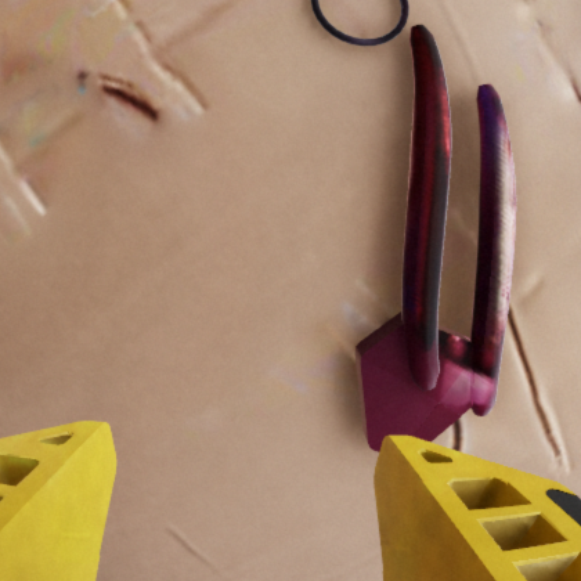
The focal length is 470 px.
Please tell me the depth of the red handled pliers at (425, 399) as seen from the camera. I need it in cm. Digits only.
17.4

If I'm looking through this camera, how far away is the point at (24, 8) in cm? Digits only.
13.2

Find the depth of the black rubber ring at (323, 21). I need it in cm. Digits only.
14.0

So is the point at (317, 14) further from the camera than 20 cm, would you say?
No.

Work out how far the black rubber ring at (323, 21) is from the red handled pliers at (425, 399). I need it in cm. Digits only.
14.1

Guess how far the point at (38, 13) is from the lens. I need it in cm. Digits only.
13.3

